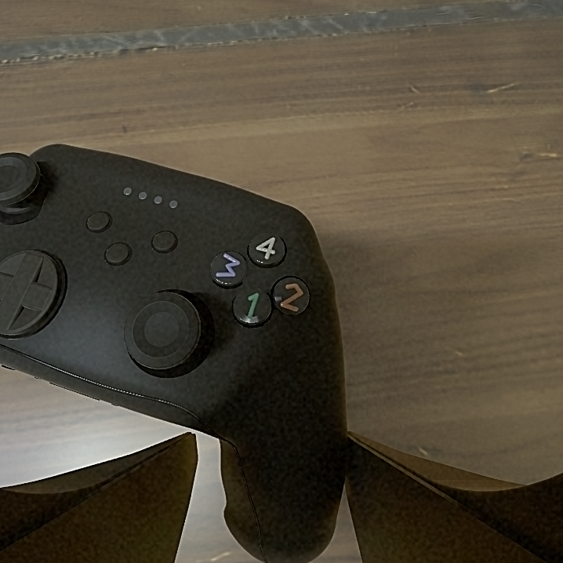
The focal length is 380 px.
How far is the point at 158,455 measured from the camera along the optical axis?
0.279ft

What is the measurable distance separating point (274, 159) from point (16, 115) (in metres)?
0.165

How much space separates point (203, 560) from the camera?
0.585 feet

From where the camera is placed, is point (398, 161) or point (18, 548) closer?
point (18, 548)

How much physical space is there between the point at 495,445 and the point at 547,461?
25 millimetres

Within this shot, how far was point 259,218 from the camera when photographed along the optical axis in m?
0.112

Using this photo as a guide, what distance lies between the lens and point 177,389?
0.097m

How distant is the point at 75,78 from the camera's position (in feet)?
0.778

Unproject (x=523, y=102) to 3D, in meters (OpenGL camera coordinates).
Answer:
(0.160, 0.120, -0.248)

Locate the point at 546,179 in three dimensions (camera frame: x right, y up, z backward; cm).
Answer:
(16.2, 6.4, -23.4)

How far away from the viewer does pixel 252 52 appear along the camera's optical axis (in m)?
0.249

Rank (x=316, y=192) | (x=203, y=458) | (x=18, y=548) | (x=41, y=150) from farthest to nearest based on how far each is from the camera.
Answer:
(x=316, y=192), (x=203, y=458), (x=41, y=150), (x=18, y=548)

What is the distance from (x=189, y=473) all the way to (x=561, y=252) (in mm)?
229

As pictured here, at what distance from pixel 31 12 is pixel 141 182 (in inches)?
9.80

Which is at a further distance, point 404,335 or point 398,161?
point 398,161

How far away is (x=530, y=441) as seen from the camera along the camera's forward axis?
0.197 m

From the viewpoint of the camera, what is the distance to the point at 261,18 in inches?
10.10

